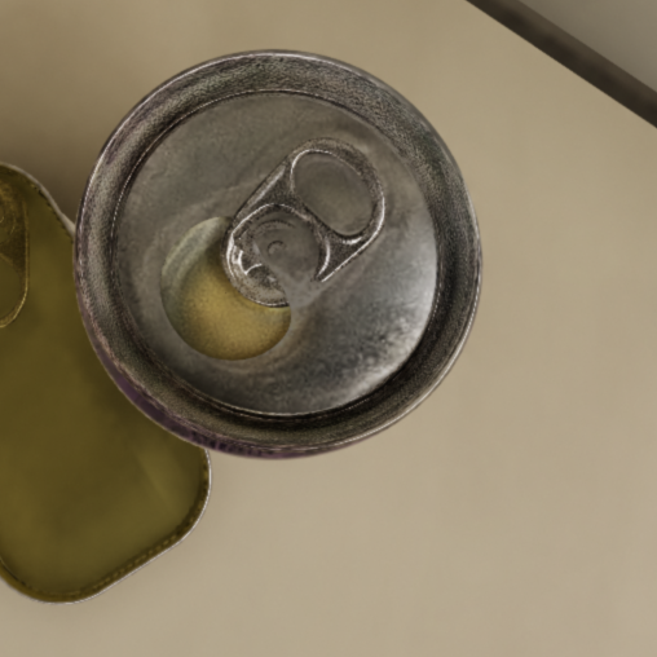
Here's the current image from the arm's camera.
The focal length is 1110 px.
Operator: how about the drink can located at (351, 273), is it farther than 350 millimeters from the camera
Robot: No
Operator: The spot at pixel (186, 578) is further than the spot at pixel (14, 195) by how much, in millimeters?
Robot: 46 millimeters
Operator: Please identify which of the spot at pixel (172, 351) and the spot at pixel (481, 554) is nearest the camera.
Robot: The spot at pixel (172, 351)
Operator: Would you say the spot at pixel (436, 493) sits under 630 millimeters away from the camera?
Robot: Yes
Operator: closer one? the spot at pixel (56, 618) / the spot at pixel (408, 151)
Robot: The spot at pixel (408, 151)
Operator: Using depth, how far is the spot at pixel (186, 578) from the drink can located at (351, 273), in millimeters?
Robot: 170 millimeters
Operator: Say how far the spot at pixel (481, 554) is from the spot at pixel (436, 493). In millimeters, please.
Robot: 20 millimeters
